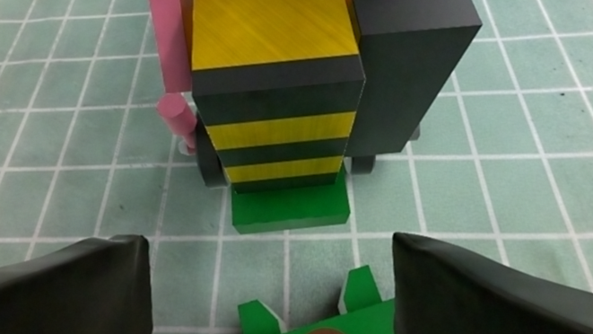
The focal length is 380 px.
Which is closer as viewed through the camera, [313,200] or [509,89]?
[313,200]

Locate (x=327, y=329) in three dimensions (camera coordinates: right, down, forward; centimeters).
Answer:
(1.2, 6.3, 16.4)

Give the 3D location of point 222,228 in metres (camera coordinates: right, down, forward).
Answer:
(-0.045, 0.034, 0.230)

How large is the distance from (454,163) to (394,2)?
186 millimetres

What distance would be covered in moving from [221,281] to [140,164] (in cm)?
9.4

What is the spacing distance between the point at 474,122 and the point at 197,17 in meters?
0.222

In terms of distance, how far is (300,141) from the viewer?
9.0 centimetres

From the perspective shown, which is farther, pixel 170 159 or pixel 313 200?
pixel 170 159

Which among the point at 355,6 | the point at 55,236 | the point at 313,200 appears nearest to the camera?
the point at 355,6

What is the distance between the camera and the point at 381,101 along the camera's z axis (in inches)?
3.70

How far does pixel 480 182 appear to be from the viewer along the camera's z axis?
9.22 inches

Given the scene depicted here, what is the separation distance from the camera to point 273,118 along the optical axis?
78 mm

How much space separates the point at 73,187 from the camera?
0.245m

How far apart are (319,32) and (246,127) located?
0.082 ft

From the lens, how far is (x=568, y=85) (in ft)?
0.842

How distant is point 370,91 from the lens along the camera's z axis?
8.9cm

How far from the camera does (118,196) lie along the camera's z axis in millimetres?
241

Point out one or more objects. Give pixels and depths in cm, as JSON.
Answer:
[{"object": "yellow black striped block", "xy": [302, 48], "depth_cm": 7.0}, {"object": "pink peg", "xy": [170, 113], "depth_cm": 17.7}]
